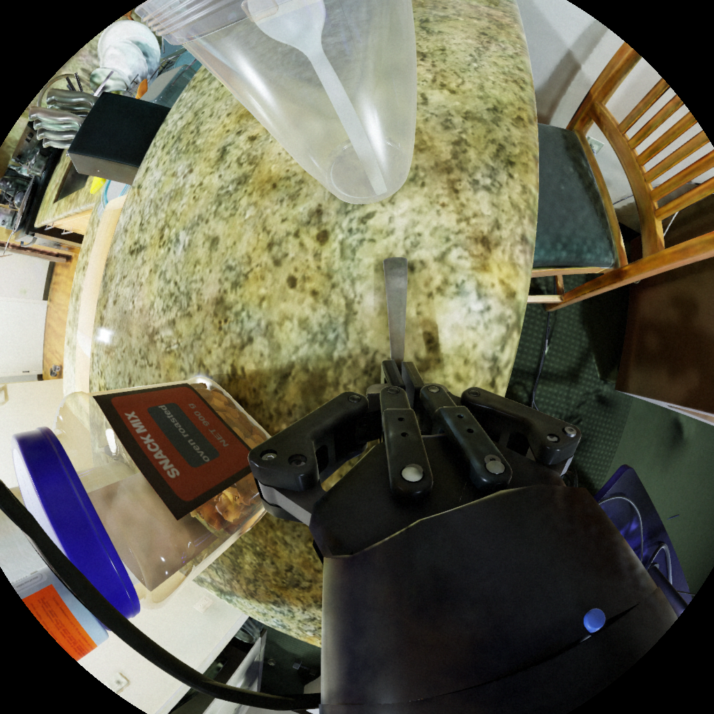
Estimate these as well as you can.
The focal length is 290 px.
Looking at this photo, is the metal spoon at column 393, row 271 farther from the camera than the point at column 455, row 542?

yes

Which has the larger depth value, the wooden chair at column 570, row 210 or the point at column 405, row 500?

wooden chair at column 570, row 210

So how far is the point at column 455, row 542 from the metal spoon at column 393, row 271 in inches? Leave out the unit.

6.5

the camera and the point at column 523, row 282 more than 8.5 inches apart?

no

